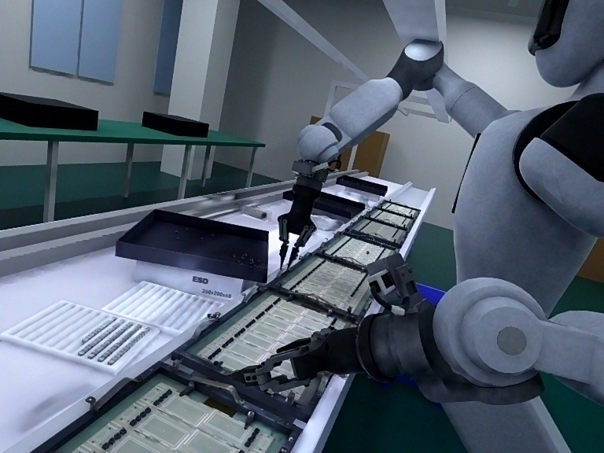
[INFO] the surface at 486,371 distance to camera: 33 centimeters.
[INFO] range to the white ribbed tray at pixel 91,333: 74 centimeters.
[INFO] camera depth of the shallow black parts bin at pixel 143,242: 107 centimeters.
[INFO] distance between the solder pallet at pixel 138,385 and the shallow black parts bin at pixel 143,242: 56 centimeters.
[INFO] camera-to-grey block at pixel 266,215 distance: 179 centimeters.
[INFO] the surface at 7,338 z-depth: 69 centimeters.
